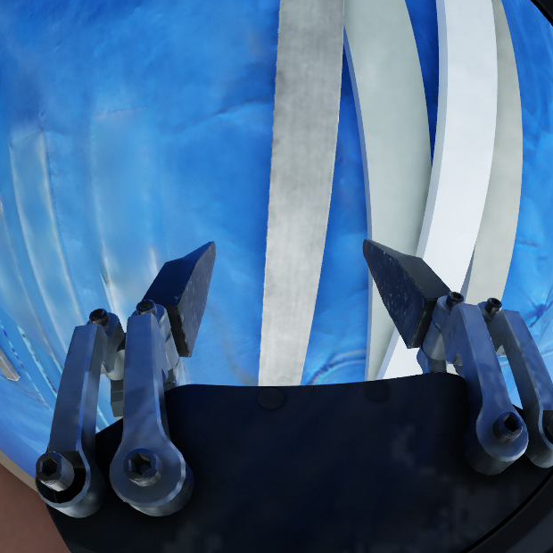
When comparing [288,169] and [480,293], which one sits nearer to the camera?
[288,169]

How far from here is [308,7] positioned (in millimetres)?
111

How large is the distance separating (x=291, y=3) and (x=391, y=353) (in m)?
0.261

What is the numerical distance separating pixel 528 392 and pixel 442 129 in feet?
0.533

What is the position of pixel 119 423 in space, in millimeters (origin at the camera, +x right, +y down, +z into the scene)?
(-26, 25, 39)

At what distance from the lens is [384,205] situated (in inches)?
7.06

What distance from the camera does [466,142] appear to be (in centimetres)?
14.0

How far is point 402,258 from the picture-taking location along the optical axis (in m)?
0.097

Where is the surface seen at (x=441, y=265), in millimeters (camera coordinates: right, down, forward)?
(118, -7, 180)

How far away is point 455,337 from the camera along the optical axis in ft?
0.186

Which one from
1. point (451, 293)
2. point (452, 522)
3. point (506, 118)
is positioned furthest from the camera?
point (506, 118)

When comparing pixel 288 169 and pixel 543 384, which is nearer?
pixel 543 384

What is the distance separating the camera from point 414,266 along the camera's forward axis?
0.092 m

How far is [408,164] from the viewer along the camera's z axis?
6.50 inches

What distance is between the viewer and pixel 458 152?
0.471 feet

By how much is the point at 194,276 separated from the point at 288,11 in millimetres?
157

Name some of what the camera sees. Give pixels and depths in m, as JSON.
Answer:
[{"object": "white metal strip", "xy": [473, 83], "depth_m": 0.122}, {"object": "long grey metal bar", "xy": [316, 76], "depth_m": 0.132}]

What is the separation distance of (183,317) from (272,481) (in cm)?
5.5
